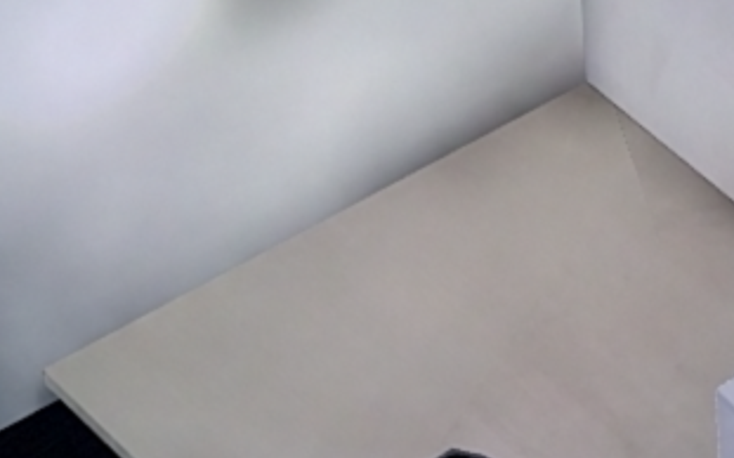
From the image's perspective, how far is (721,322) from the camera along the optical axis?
4947 mm

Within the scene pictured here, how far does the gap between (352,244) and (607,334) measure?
30.9 cm

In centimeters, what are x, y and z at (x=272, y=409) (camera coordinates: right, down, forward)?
(-9.9, 18.9, 491.6)

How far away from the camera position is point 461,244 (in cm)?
505.2

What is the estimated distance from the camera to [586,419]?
15.985 feet

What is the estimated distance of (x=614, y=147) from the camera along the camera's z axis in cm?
513.1

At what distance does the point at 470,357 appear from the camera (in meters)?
4.94

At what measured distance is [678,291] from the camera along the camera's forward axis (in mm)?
4981

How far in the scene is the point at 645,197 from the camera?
507.7 centimetres

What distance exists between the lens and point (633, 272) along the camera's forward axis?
197.03 inches

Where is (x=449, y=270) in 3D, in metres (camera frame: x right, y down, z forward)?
(0.089, 0.044, 5.028)

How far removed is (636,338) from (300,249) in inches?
15.31

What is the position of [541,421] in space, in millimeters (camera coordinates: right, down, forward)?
(182, 200, 4875)

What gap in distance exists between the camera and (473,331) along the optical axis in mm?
4967

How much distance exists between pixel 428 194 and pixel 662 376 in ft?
1.21
